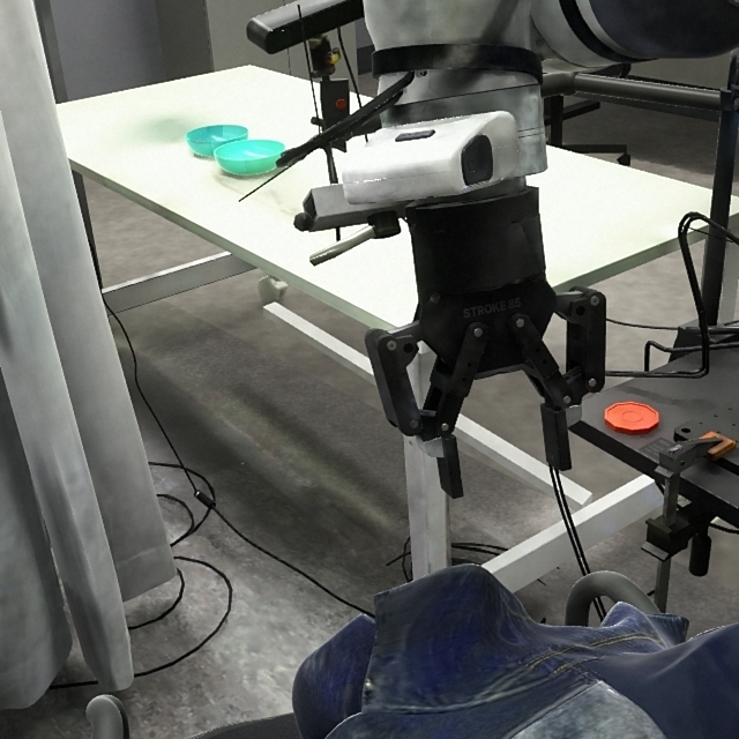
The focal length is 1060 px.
greater camera distance (the teal bowl seen at (240, 157), the orange cap seen at (627, 423)) = the teal bowl
range to the spot at (22, 43) = 1.49m
the spot at (477, 216) range from camera = 0.56m
